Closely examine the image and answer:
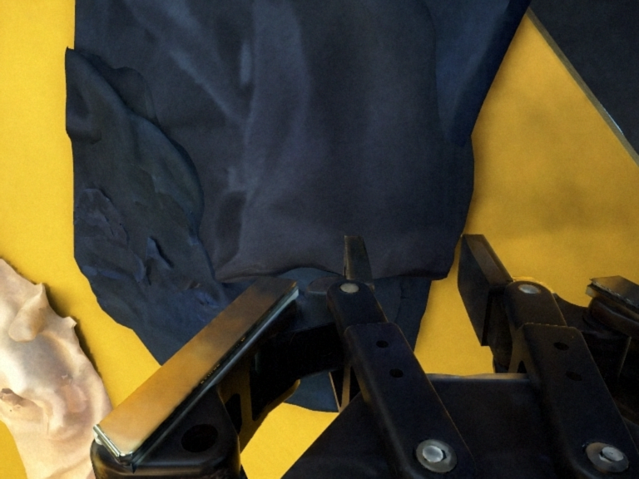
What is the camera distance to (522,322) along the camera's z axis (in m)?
0.110

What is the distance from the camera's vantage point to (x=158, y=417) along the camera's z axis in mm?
79

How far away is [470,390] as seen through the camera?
92mm

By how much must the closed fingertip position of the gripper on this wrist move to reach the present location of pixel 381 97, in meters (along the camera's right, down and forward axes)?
(-0.009, -0.058, 0.003)

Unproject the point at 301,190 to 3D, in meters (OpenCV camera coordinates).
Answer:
(-0.008, -0.020, 0.201)

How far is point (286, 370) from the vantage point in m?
0.121

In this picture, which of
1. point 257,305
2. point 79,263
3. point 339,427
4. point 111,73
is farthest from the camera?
point 79,263

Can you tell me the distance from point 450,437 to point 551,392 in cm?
2.3

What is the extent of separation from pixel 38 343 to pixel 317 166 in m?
0.259

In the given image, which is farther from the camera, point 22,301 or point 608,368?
point 22,301

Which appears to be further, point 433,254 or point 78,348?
point 78,348

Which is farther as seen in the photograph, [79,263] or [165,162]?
[79,263]

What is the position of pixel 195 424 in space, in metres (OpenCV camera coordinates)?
(-0.021, 0.032, 0.082)

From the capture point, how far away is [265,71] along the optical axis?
18.5 cm

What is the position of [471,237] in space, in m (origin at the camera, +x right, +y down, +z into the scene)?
(0.051, -0.001, 0.161)

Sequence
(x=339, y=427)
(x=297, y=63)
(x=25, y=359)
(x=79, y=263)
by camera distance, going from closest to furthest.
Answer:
(x=339, y=427) → (x=297, y=63) → (x=79, y=263) → (x=25, y=359)

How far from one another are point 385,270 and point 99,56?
164 mm

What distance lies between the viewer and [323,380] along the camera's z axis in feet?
0.819

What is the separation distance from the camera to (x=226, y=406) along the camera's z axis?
0.105 m

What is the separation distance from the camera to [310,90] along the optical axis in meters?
0.181

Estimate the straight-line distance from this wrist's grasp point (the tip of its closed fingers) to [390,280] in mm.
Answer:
43

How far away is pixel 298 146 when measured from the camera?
192 mm

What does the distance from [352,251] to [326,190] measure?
2.02 inches

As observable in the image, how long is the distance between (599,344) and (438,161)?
87mm

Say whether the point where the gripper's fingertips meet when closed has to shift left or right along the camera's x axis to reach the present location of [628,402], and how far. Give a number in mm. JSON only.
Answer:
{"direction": "right", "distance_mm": 45}

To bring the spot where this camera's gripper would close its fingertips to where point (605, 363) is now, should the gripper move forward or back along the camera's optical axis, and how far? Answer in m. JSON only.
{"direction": "back", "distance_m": 0.053}
